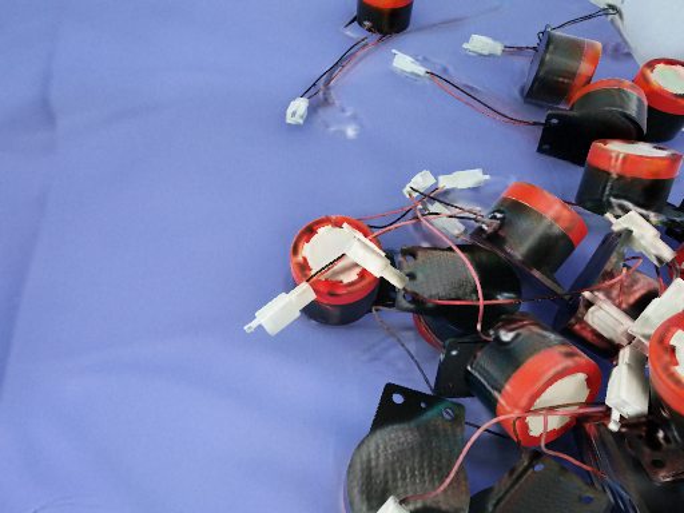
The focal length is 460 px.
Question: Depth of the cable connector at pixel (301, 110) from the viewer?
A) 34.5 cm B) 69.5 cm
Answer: A)

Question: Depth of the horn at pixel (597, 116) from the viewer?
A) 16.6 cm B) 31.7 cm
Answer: B)

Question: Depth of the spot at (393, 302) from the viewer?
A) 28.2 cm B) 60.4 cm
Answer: A)

